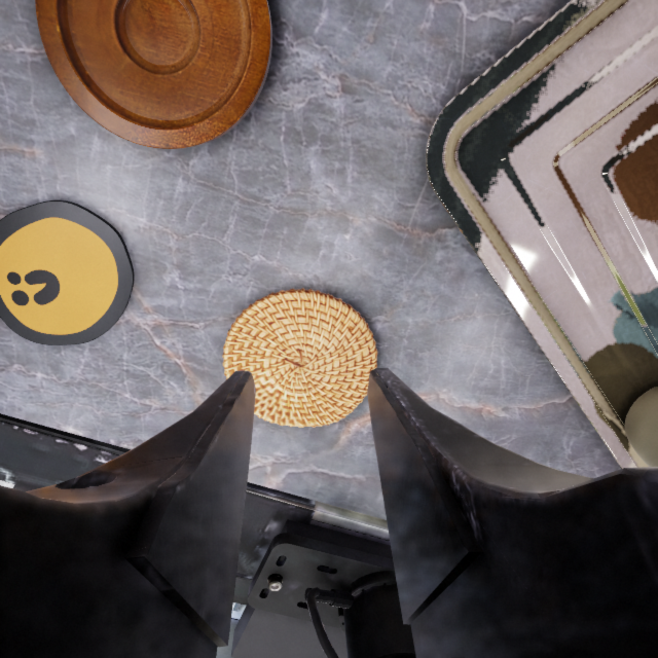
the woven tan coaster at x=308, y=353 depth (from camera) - 305 mm.
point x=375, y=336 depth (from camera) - 313 mm.
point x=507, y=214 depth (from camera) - 285 mm.
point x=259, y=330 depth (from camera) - 298 mm.
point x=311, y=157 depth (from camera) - 268 mm.
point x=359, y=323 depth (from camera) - 300 mm.
